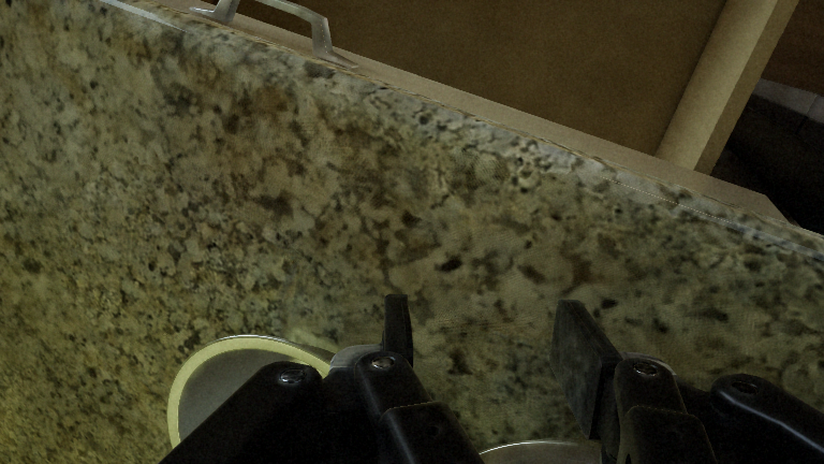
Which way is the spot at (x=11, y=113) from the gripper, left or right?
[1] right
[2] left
[2]
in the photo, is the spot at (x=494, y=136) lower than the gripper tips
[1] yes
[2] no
[2]
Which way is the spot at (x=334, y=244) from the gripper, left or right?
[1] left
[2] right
[1]
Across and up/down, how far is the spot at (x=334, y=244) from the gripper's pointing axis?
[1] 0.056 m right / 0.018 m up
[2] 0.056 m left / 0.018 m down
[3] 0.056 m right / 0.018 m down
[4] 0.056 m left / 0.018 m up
[2]
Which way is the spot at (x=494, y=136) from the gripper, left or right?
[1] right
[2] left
[1]
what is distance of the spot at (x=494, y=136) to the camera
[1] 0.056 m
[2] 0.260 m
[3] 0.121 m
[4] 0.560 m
[2]
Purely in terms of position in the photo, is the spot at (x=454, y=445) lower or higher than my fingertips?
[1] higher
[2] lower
[2]
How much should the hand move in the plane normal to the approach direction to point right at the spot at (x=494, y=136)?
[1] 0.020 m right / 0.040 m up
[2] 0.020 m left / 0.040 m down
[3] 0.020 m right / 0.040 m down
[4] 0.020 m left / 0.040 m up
[1]
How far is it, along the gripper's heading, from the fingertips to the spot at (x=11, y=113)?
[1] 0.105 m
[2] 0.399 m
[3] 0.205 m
[3]
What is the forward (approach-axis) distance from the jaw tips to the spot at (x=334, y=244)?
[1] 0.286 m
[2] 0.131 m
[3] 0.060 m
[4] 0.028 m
[2]
